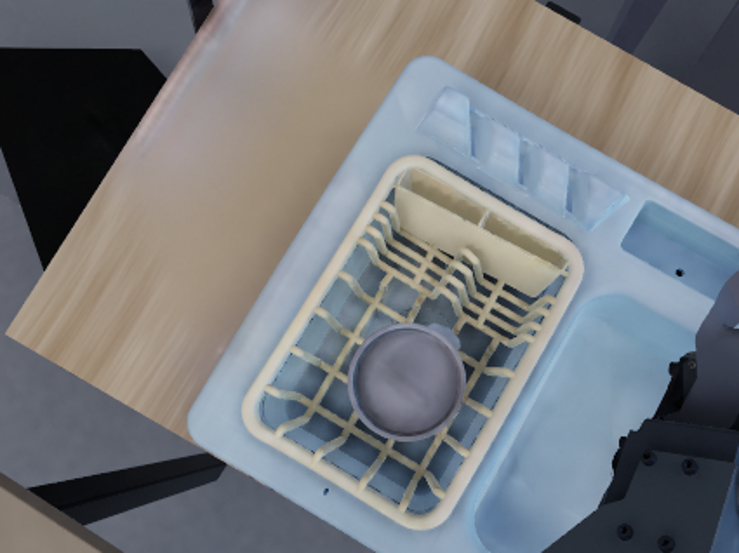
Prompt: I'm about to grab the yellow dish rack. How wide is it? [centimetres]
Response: approximately 12.9 centimeters

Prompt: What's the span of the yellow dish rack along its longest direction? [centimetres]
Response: approximately 18.4 centimeters

